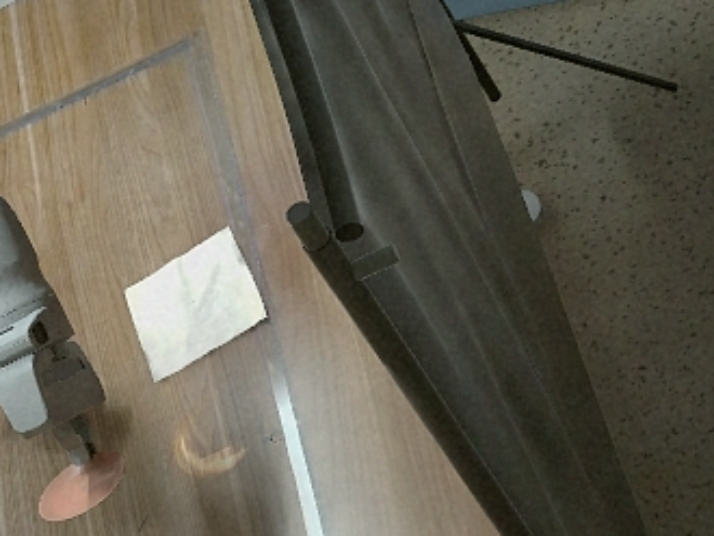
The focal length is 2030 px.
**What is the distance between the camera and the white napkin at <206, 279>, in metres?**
2.36 m

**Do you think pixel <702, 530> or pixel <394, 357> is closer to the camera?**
Pixel <394, 357>

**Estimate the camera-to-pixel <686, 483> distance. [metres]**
2.96 m

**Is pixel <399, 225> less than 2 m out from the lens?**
Yep

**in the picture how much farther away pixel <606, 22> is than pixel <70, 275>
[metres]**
1.02 m

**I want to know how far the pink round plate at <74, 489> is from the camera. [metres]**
2.03 m

